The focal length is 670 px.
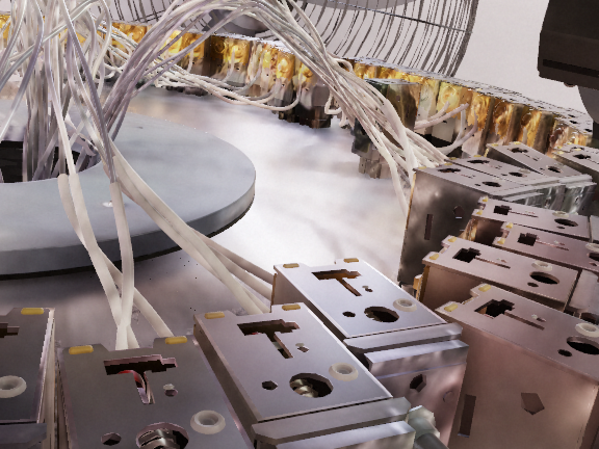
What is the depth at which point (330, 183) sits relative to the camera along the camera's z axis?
17.85 inches

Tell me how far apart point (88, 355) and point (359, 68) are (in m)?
0.51

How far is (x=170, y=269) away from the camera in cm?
29.6

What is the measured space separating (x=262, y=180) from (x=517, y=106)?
171mm

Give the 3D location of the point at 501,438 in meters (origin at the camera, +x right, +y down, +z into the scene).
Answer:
(0.038, 0.040, 0.128)

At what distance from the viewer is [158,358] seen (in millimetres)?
106

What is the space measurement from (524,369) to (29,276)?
0.696 feet

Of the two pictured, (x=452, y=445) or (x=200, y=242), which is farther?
(x=200, y=242)

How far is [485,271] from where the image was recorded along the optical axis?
6.05 inches

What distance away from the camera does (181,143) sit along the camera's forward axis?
0.46 m

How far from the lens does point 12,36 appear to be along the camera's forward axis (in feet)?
0.84

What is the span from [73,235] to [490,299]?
0.656 ft

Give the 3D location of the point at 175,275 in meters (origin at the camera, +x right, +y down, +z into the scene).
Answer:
(-0.054, 0.022, 0.290)

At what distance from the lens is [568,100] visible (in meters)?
1.44

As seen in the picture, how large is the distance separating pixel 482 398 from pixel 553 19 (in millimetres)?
87

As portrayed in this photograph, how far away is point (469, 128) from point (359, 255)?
0.19 meters

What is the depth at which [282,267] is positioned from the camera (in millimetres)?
143

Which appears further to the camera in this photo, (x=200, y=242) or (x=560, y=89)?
(x=560, y=89)

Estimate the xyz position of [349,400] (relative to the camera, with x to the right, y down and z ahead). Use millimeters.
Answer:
(7, 26, 100)

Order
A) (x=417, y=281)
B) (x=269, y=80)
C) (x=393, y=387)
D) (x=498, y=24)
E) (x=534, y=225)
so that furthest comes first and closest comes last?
(x=498, y=24) → (x=269, y=80) → (x=534, y=225) → (x=417, y=281) → (x=393, y=387)

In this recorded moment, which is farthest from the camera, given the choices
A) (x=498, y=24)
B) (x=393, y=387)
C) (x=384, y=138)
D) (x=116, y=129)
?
(x=498, y=24)

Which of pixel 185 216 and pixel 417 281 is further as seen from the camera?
pixel 185 216

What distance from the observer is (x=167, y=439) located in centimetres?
9.2
